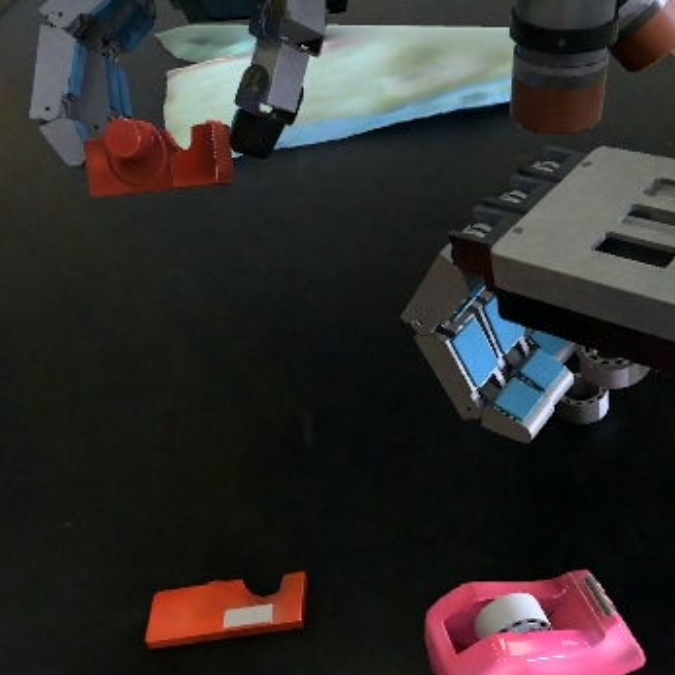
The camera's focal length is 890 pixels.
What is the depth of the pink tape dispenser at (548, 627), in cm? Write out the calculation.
True size ≈ 9.5 cm
Edges: (433, 673), (612, 603)
Apparent size = √((612 − 433)² + (673 − 603)²) = 192 px
Distance from the camera = focal length × true size / apparent size = 890 × 9.5 / 192 = 44.0 cm
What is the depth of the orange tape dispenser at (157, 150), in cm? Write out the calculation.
True size ≈ 3.8 cm
Edges: (155, 126), (161, 190)
Apparent size = √((161 − 155)² + (190 − 126)²) = 64 px
Distance from the camera = focal length × true size / apparent size = 890 × 3.8 / 64 = 52.8 cm
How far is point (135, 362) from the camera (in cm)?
75.1
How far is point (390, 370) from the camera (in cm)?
68.4
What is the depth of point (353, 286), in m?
0.793
